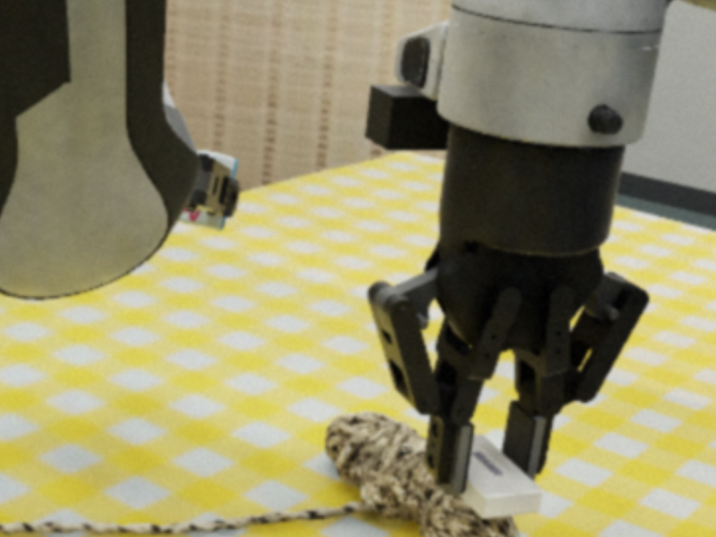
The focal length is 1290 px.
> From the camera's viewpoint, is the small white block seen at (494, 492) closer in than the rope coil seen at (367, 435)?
yep
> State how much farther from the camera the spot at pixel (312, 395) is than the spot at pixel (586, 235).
316 millimeters
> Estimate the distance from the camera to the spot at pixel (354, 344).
957 millimeters
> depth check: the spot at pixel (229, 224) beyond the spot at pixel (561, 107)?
yep
